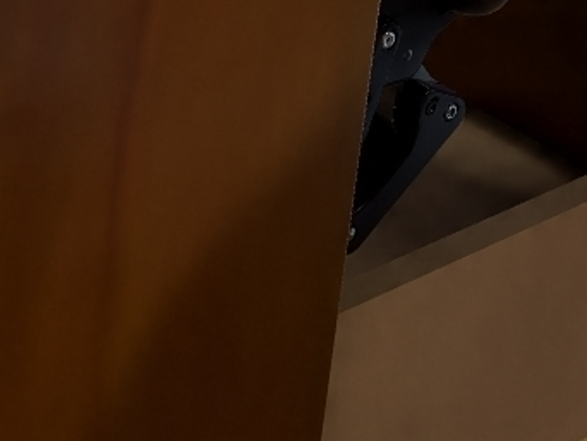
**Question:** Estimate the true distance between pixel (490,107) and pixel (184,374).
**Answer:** Best guess: 36.4 centimeters.

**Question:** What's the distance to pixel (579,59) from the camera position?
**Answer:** Around 86.4 centimeters.

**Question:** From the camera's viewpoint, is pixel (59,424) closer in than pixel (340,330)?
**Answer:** yes

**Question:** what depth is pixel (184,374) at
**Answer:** 56.2 centimeters or so.

